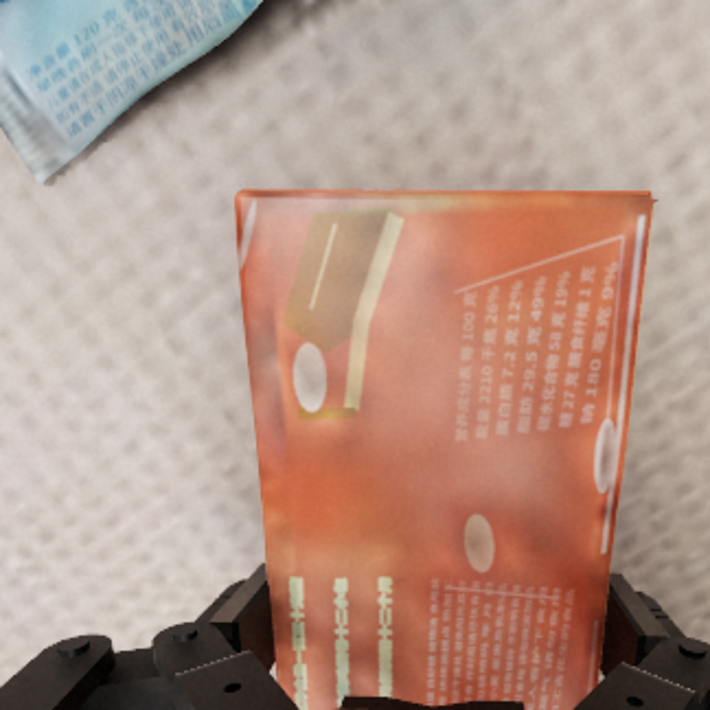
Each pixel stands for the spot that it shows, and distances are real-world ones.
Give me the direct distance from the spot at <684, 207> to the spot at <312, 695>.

About 0.17 metres, straight-line.

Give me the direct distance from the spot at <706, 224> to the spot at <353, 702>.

About 0.16 metres, straight-line.

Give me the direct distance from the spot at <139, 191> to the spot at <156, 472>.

About 0.08 metres, straight-line.

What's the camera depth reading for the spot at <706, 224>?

Maybe 0.16 metres.

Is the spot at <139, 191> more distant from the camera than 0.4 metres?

no

